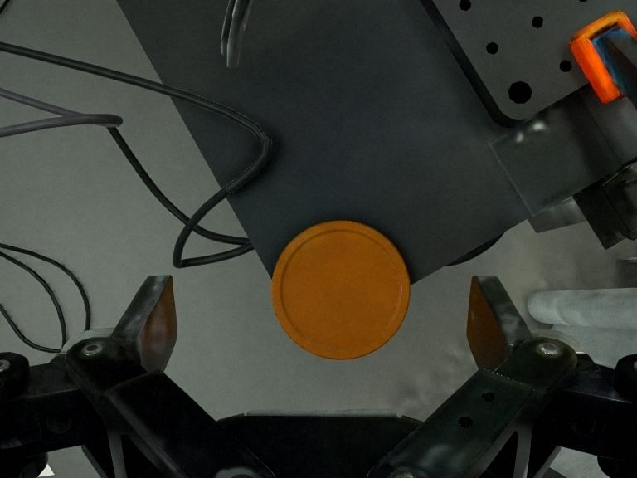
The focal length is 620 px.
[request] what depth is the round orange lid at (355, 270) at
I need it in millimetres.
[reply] 303 millimetres
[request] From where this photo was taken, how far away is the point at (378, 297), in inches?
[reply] 11.9 inches
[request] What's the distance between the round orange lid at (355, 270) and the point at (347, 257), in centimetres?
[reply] 0.7 centimetres
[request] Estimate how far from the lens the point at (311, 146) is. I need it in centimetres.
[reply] 31.4 centimetres
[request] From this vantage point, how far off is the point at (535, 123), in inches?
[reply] 12.2 inches
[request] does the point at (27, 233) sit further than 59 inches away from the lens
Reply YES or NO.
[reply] NO
